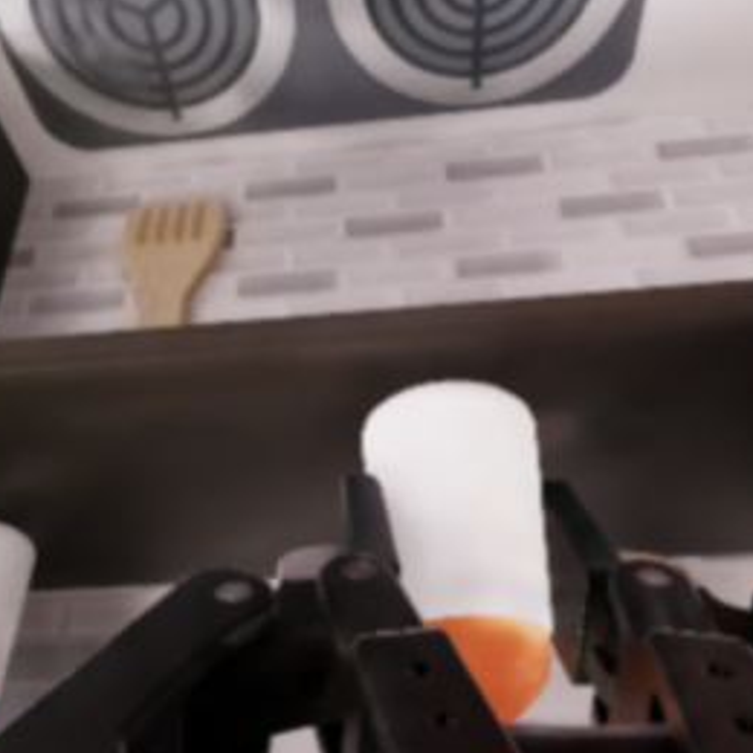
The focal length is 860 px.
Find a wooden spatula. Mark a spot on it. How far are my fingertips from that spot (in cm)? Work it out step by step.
Where the fingertips would meet: pixel (449, 522), depth ≈ 17.2 cm
Wooden spatula: pixel (183, 253), depth ≈ 36.2 cm
Ahead = object depth − fingertip depth = 36.2 − 17.2 = 19.0 cm
Right of the fingertips ≈ -8.5 cm
Down from the fingertips ≈ -8.5 cm
Distance = √(ahead² + right² + down²) = √(19.0² + (-8.5)² + (-8.5)²) = 22.5 cm
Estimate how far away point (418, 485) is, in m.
0.154
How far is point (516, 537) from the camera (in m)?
0.149
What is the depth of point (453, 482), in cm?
15.2
